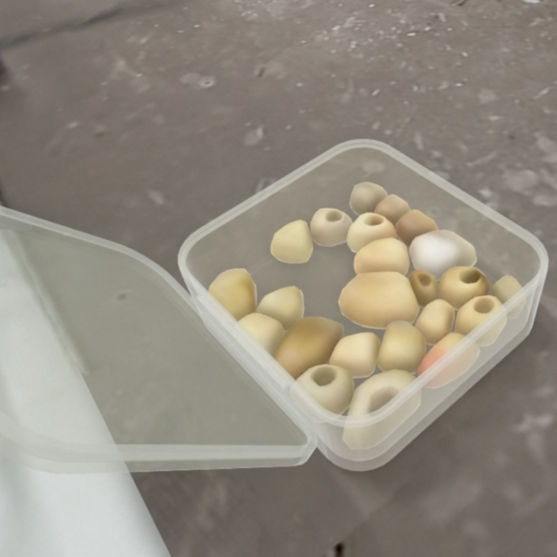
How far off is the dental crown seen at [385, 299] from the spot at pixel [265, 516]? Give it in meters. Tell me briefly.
About 0.045 meters, straight-line.

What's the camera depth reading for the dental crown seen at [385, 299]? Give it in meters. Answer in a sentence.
I'd say 0.133 meters.

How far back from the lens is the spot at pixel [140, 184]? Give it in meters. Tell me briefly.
Looks like 0.185 meters.

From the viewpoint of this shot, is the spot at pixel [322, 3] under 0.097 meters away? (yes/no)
no

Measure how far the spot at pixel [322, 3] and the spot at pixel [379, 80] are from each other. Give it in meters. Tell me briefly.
About 0.056 meters, straight-line.

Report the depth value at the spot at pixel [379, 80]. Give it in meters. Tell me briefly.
About 0.202 meters from the camera.

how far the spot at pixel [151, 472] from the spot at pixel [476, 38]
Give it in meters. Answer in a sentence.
It comes to 0.164 meters.

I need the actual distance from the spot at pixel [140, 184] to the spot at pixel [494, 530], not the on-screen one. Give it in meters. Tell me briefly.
Best guess: 0.123 meters.

